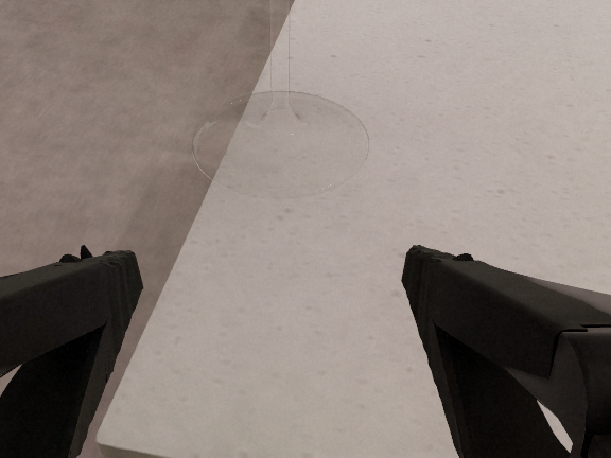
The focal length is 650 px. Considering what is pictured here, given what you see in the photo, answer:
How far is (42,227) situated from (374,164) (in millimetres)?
1437

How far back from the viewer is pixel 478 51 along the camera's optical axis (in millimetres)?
352

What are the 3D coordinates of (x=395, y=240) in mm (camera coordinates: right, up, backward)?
(34, -4, -245)

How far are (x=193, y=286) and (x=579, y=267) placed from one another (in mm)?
139

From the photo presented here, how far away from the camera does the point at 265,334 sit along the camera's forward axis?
0.696 ft

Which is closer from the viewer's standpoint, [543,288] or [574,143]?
[543,288]

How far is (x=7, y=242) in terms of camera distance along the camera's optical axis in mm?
1515

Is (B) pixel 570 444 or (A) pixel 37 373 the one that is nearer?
(A) pixel 37 373

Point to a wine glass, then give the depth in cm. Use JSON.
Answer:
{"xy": [285, 131], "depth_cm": 27.4}

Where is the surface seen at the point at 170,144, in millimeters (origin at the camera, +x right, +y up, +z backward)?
(-377, 235, -1804)

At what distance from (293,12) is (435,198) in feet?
0.57

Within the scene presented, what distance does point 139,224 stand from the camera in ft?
5.15

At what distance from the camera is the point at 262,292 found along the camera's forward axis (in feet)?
0.74

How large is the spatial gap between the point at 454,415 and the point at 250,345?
0.11 m

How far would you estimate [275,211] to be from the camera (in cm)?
25.5

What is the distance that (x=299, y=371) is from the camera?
20.2 centimetres

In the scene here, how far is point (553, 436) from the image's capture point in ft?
0.35

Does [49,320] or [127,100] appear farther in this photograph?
[127,100]
